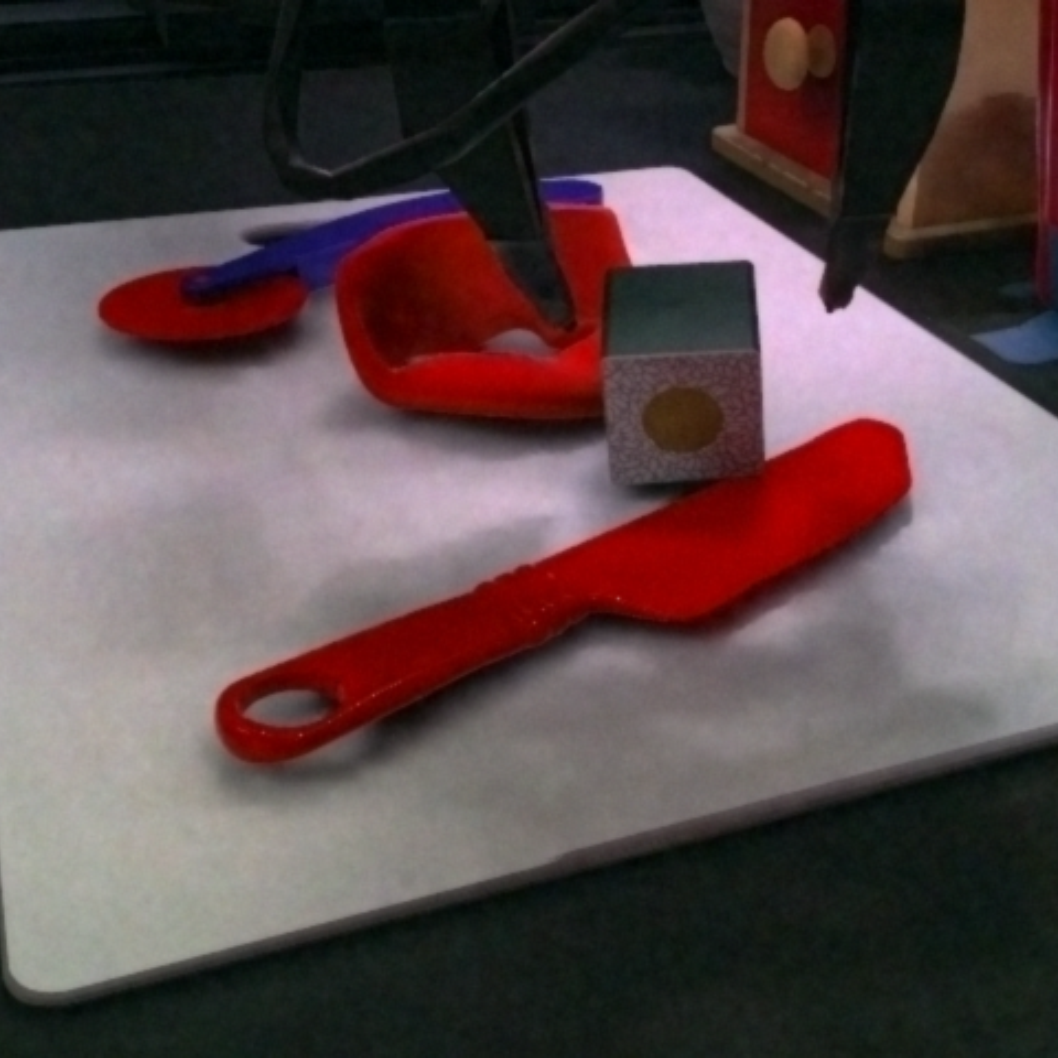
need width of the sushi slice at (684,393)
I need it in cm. 3.6 centimeters
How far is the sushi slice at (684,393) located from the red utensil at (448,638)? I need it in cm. 8.8 centimeters
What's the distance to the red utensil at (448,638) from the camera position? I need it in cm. 30.5 centimeters
